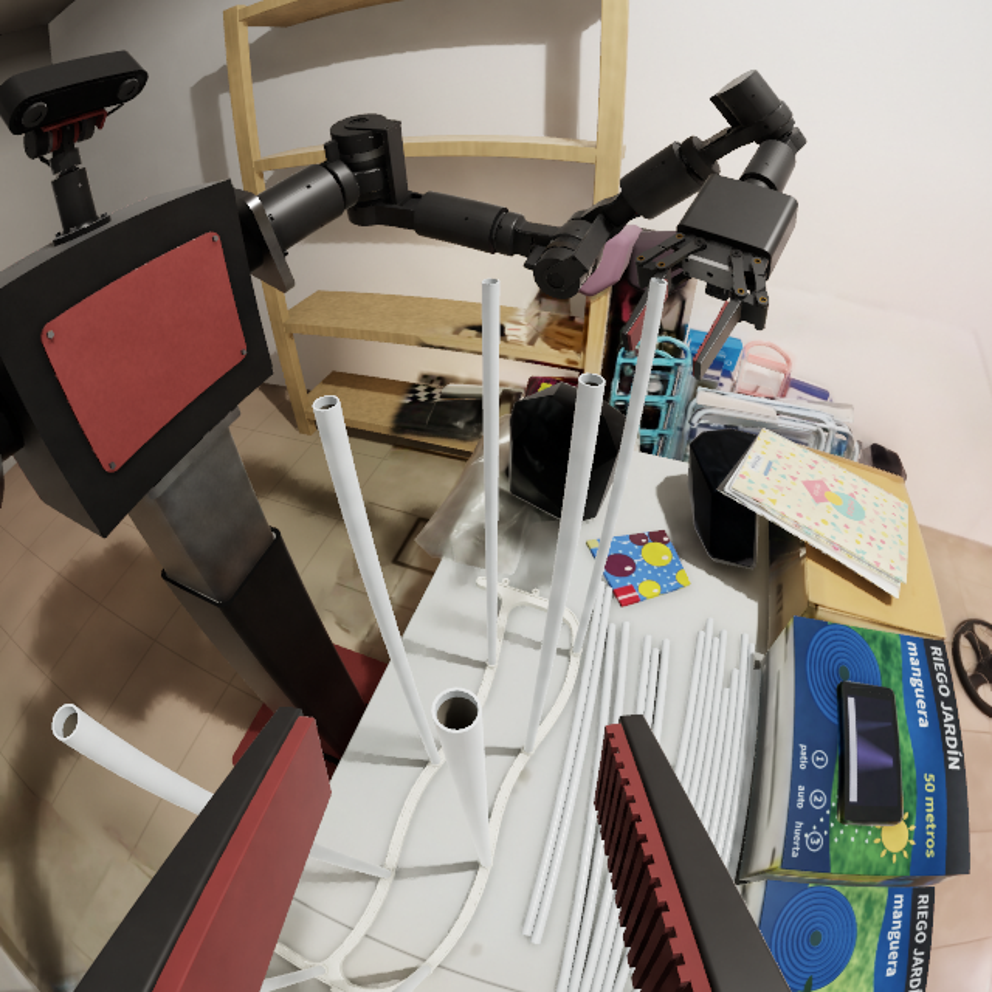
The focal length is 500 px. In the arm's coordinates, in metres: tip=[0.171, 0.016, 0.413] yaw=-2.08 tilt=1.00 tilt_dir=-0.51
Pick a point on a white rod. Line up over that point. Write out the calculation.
White rod: pixel (650, 346)
Where the gripper would land: (487, 875)
Gap right in the image: about 0.113 m
Gap up in the image: about 0.281 m
Image right, in the arm's axes = (cos(yaw), sin(yaw)) = (cos(-2.08), sin(-2.08)) = (-0.487, -0.873)
Image up, in the arm's axes = (-sin(yaw), cos(yaw)) = (0.873, -0.487)
Move = gap right * image right + gap up * image up = 0.113 * (-0.487, -0.873) + 0.281 * (0.873, -0.487) = (0.190, -0.235) m
New position = tip + move = (0.171, 0.016) + (0.190, -0.235) = (0.361, -0.219) m
Distance to move = sqrt(0.190^2 + (-0.235)^2) = 0.302 m
Lined up already (within 0.02 m)? 0.302 >= 0.02, so no
